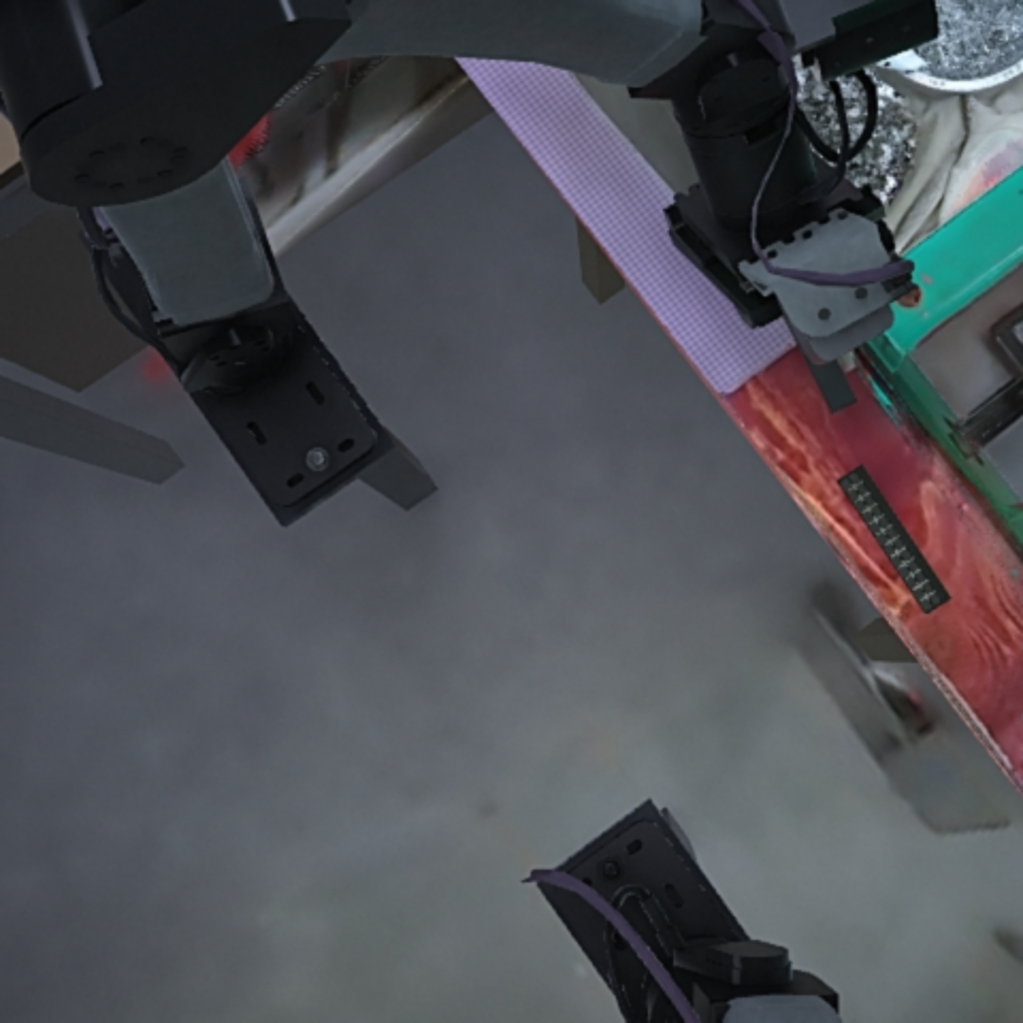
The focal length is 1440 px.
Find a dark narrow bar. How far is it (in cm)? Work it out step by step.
Pixel: (877, 512)
Endpoints: (849, 473), (938, 607)
Apparent size = √((938 - 849)² + (607 - 473)²) = 161 px
True size ≈ 9.3 cm
Distance = focal length · true size / apparent size = 1440 · 9.3 / 161 = 83.2 cm
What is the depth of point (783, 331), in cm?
85.3
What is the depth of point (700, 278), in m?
0.85
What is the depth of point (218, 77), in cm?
43.0
